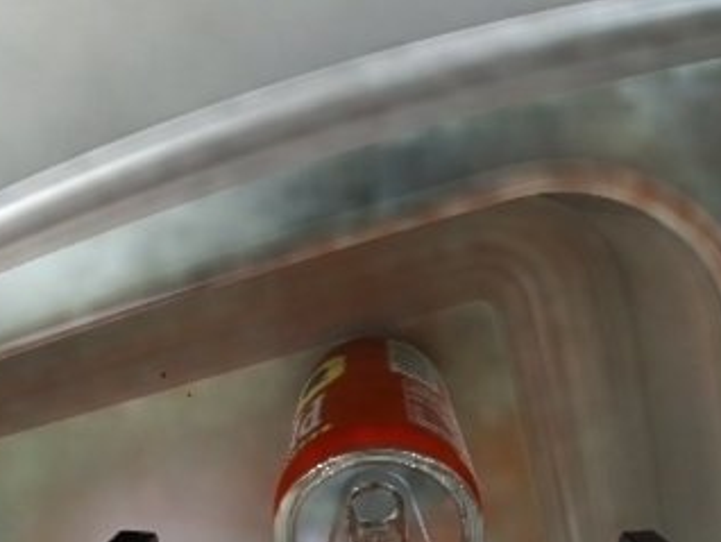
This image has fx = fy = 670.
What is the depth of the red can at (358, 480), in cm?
17.3
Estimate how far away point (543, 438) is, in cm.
26.5
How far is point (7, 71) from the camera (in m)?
0.128
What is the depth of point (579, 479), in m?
0.265
